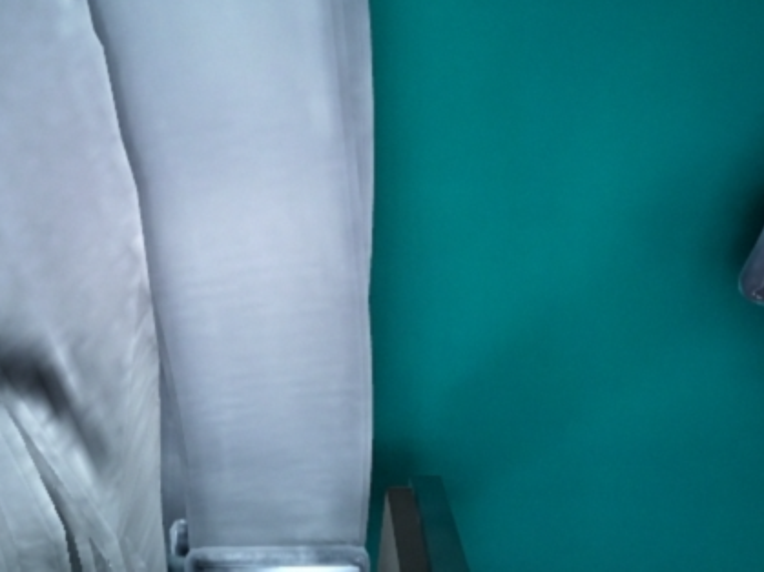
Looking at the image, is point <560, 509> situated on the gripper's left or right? Right, as far as I can tell.
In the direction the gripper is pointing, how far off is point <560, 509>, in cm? That'd be 0.7 cm.
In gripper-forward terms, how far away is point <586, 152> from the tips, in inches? 0.3 in from the fingertips.
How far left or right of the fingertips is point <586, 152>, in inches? About 1.3 in right, I think.
